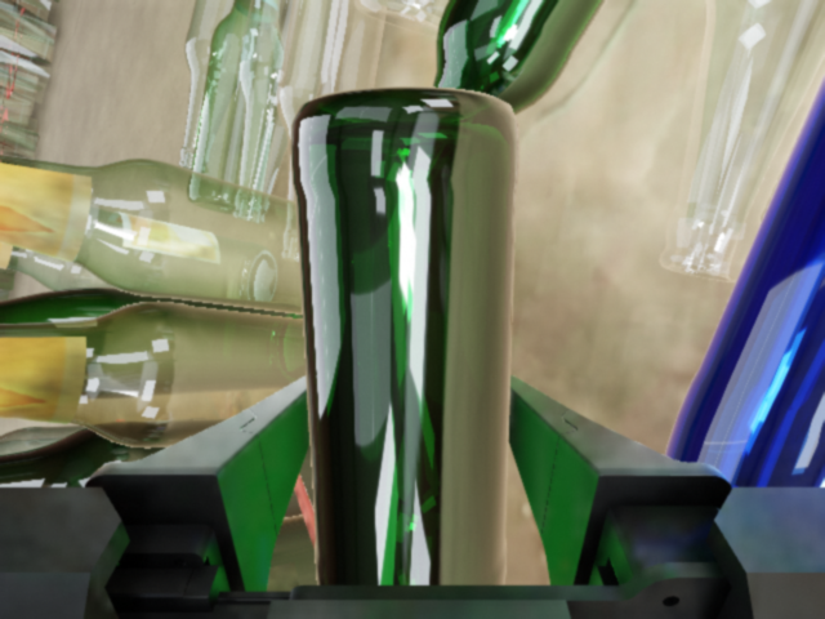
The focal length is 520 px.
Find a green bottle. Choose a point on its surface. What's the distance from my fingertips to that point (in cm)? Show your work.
Where the fingertips would meet: at (415, 383), depth ≈ 18.1 cm
Green bottle: at (424, 324), depth ≈ 12.7 cm
Ahead = object depth − fingertip depth = 12.7 − 18.1 = -5.4 cm
Right of the fingertips ≈ 0.2 cm
Down from the fingertips ≈ -2.2 cm
Straight-line distance = √(ahead² + right² + down²) = √((-5.4)² + 0.2² + (-2.2)²) = 5.8 cm
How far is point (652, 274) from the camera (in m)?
0.225
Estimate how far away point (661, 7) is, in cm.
23.5
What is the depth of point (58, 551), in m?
0.090
